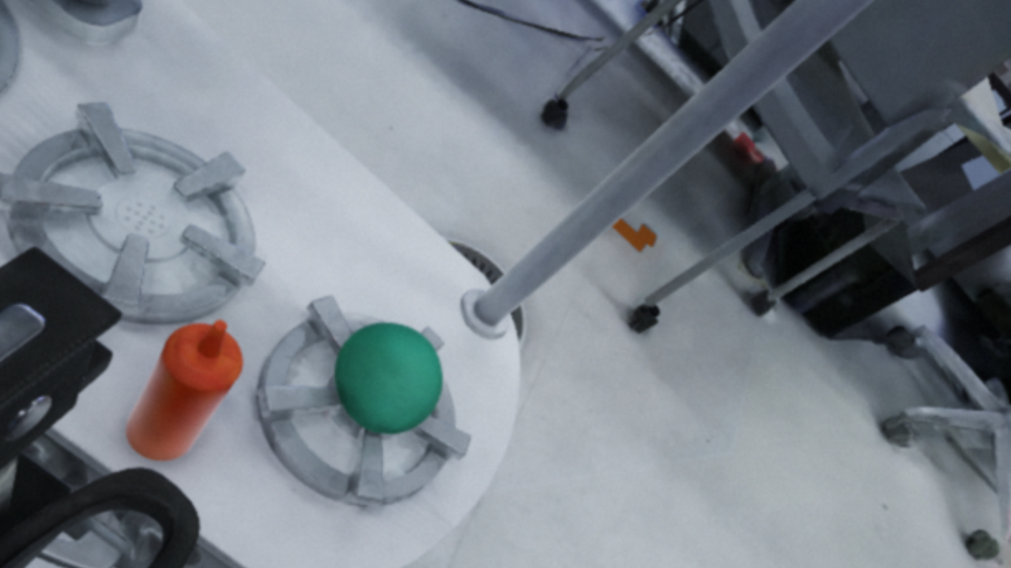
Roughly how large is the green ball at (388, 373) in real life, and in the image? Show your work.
True size ≈ 6.8 cm
Endpoints: (388, 321), (388, 435)
Size in pixels = 435 - 321 = 114 px
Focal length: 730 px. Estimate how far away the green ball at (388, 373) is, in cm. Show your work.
Distance = focal length · true size / size in pixels = 730 · 6.8 / 114 = 43.5 cm
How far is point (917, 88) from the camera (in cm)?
109.8
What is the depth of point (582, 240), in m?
0.489
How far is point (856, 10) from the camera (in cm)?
35.1
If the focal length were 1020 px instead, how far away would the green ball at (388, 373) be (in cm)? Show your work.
Distance = focal length · true size / size in pixels = 1020 · 6.8 / 114 = 60.8 cm
